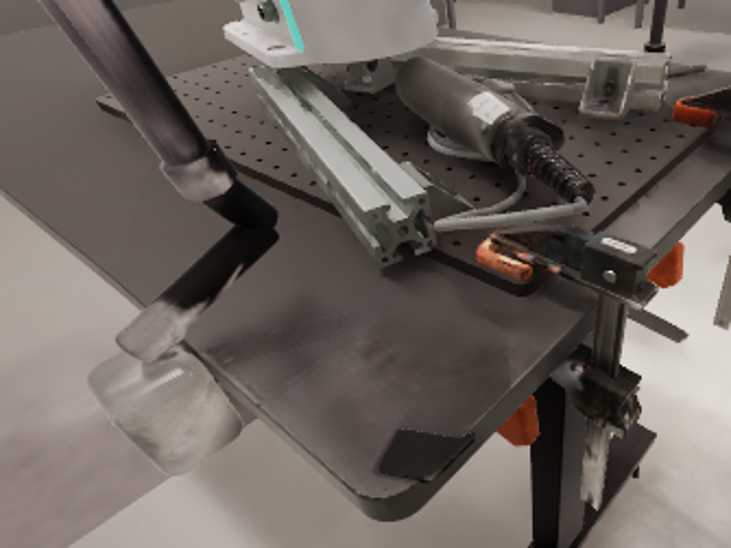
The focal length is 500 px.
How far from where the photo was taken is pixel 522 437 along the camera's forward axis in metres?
0.381

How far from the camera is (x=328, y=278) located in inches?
13.47

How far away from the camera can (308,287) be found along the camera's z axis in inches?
13.35

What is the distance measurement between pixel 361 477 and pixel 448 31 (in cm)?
75.7

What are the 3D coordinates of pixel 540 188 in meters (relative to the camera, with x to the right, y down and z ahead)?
(0.132, -0.063, 0.359)

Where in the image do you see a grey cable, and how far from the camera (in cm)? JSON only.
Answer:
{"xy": [500, 219], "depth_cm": 23.7}

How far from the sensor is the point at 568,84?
47.9 cm

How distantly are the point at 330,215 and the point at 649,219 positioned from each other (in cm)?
23.5

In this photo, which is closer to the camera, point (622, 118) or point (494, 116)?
point (494, 116)

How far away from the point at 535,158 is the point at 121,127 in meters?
0.490

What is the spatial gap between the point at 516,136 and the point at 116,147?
425 mm

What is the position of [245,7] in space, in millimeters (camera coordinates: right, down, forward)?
(-94, -246, 565)

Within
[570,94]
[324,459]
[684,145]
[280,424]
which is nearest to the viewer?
[324,459]

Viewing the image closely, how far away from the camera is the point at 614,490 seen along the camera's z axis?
0.783 meters

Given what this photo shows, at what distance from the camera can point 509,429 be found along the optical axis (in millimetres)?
390

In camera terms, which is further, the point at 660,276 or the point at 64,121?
the point at 64,121

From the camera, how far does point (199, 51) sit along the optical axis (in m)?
0.891

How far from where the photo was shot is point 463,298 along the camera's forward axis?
0.295m
